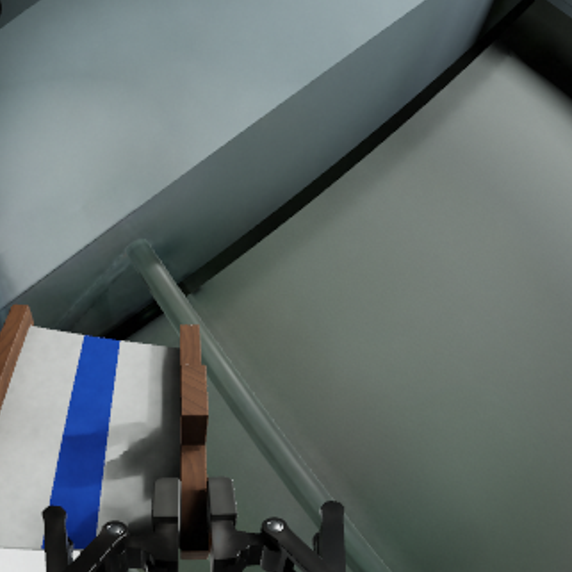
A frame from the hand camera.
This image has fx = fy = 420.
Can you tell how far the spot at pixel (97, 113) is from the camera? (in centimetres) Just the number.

78.5

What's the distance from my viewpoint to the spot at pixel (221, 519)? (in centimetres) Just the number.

11.7

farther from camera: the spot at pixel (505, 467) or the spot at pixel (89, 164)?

spot at pixel (505, 467)

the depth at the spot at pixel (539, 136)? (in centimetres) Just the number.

114.1

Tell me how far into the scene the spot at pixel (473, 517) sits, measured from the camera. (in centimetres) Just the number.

90.6

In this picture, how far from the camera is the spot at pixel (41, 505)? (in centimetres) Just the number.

12.1

